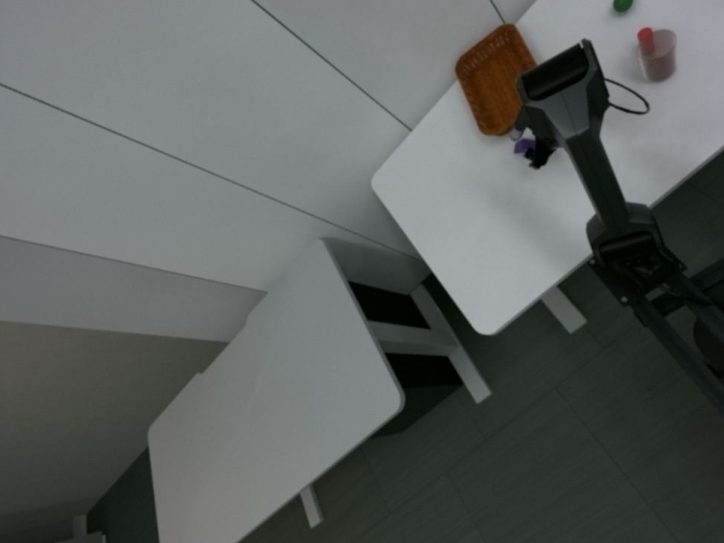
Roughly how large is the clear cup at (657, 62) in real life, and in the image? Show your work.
Physical span ≈ 10.5 cm
Edge pixels: (657, 30), (657, 82)
Span in the image = 82 − 30 = 52 px
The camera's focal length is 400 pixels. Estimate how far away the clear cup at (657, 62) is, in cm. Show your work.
Distance = focal length × physical span ÷ span in the image = 400 × 10.5 ÷ 52 = 80.8 cm
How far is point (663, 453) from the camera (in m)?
1.291
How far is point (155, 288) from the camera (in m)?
1.301
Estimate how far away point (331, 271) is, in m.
1.364
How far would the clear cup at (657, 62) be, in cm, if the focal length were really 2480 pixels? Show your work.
Distance = focal length × physical span ÷ span in the image = 2480 × 10.5 ÷ 52 = 500.8 cm
